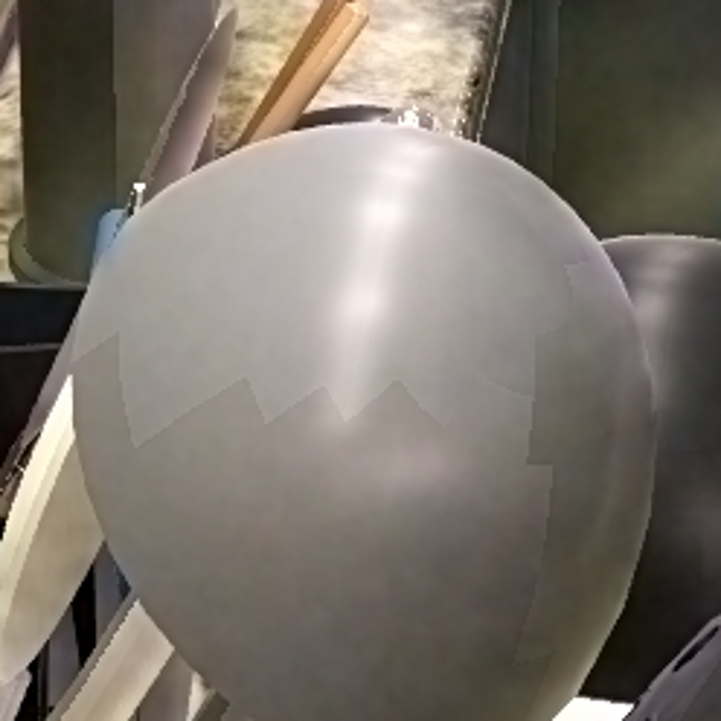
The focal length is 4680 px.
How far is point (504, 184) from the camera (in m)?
0.553
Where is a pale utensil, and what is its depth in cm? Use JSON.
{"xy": [71, 539], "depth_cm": 74.2}
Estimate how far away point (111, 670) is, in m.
0.660
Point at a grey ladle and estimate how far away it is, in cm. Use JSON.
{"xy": [391, 446], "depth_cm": 53.0}
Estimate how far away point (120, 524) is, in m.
0.538
